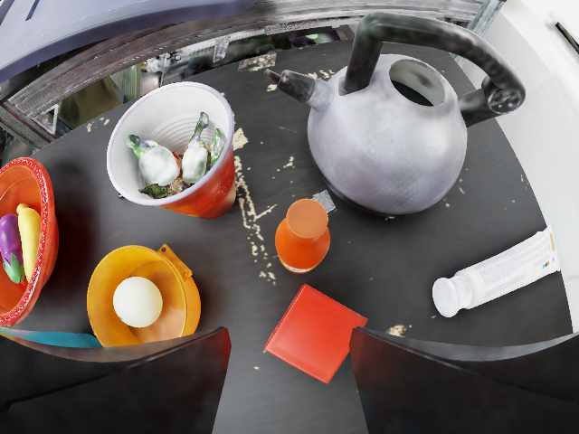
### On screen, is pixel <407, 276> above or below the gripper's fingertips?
In the picture, pixel <407, 276> is above the gripper's fingertips.

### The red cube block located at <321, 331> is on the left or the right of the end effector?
To grasp the red cube block located at <321, 331>, the jaws have to slide right.

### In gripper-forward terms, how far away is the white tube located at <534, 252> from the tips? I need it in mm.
Along the tool axis, the white tube located at <534, 252> sits beyond the tool tip by 91 mm.

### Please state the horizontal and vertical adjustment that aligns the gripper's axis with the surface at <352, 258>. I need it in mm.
The alignment correction needed for the surface at <352, 258> in the tool frame is 50 mm to the right and 43 mm down.

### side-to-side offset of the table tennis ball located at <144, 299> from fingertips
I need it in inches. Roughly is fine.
To line the gripper up with the table tennis ball located at <144, 299>, it needs to move 4 in to the left.

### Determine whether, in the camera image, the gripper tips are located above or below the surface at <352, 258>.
In the camera image, the gripper tips are below the surface at <352, 258>.

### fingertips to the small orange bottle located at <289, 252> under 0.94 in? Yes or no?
no

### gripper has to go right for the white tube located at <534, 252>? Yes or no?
yes

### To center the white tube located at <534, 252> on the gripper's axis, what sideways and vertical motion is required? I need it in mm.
The sideways and vertical offset from the gripper's axis to the white tube located at <534, 252> is 233 mm to the right and 33 mm down.

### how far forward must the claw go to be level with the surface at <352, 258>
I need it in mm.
Along the gripper's pointing direction, the surface at <352, 258> lies ahead of the fingertips by 114 mm.

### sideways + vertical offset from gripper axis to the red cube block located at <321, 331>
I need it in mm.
In gripper coordinates, pointing the fingers straight at the red cube block located at <321, 331> calls for a shift of 19 mm to the right and 50 mm down.

